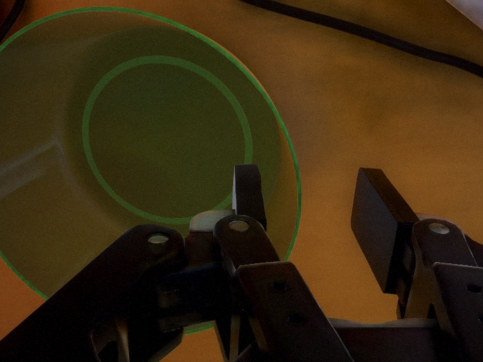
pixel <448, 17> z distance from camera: 18.5 centimetres
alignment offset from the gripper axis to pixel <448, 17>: 5.2 centimetres right and 4.9 centimetres up
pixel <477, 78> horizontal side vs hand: right
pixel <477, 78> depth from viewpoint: 19.0 centimetres
